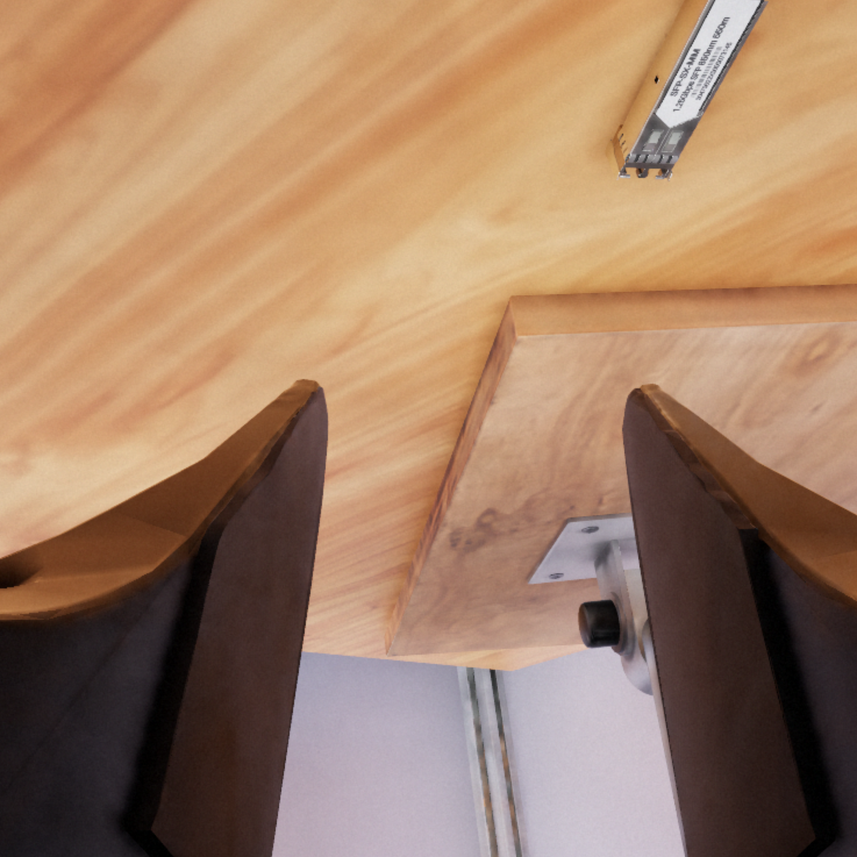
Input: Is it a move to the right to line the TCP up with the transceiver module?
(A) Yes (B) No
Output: (A)
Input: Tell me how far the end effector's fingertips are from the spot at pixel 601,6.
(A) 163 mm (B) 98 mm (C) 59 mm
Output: (B)
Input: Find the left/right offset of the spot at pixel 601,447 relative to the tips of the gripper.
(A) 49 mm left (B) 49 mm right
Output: (B)
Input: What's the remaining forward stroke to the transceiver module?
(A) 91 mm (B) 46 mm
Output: (A)
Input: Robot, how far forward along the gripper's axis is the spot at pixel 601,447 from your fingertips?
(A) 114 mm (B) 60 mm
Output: (A)
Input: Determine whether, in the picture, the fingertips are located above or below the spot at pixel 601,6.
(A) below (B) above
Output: (A)
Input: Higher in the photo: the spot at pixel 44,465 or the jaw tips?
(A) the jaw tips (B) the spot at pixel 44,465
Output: (A)
